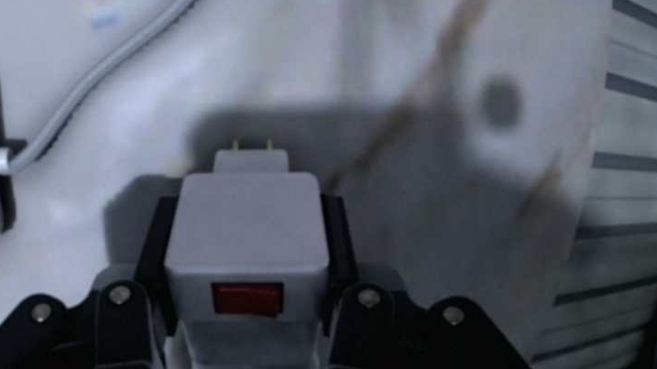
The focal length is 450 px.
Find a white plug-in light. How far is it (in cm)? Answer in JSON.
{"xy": [267, 241], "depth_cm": 11.1}
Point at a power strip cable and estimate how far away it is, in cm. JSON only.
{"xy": [42, 137], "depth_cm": 14.9}
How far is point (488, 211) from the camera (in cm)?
20.0
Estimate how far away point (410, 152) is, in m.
0.184
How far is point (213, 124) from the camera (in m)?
0.168
